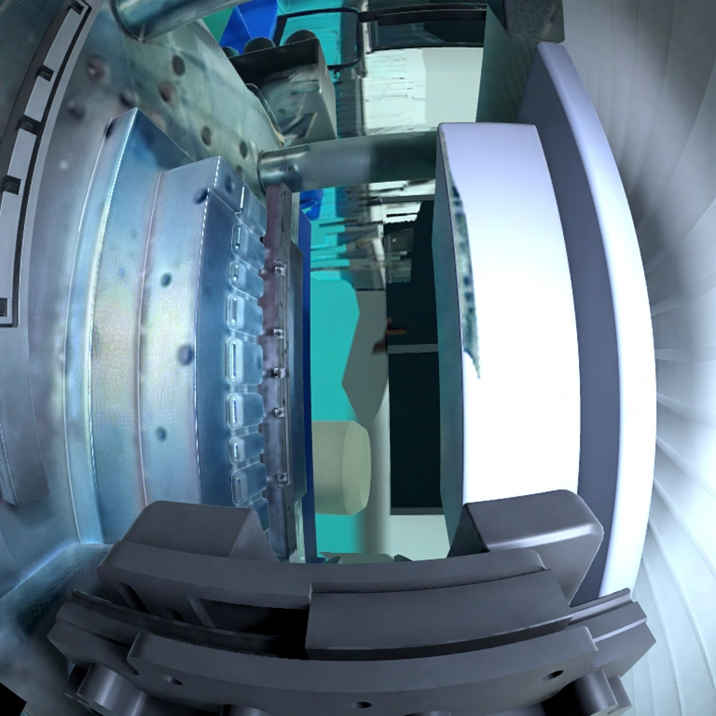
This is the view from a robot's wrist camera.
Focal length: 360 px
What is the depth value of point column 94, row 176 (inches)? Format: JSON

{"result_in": 4.4}

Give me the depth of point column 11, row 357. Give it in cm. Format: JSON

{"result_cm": 6.6}

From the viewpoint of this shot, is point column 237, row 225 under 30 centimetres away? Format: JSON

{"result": true}

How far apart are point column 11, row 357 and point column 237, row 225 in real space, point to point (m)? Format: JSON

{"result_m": 0.112}

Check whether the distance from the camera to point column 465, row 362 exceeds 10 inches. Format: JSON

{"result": false}

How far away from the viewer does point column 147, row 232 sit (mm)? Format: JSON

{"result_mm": 132}

